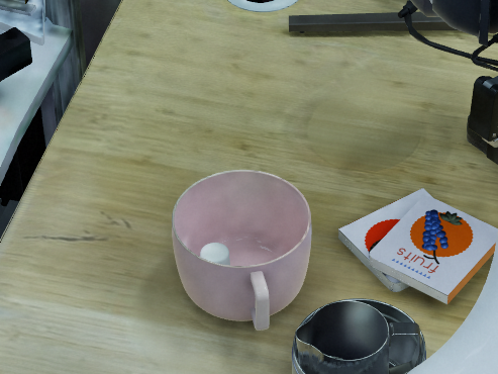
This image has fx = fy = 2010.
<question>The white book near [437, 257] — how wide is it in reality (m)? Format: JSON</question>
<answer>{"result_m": 0.09}</answer>
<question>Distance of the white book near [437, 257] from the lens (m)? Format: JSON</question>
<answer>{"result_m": 1.86}</answer>
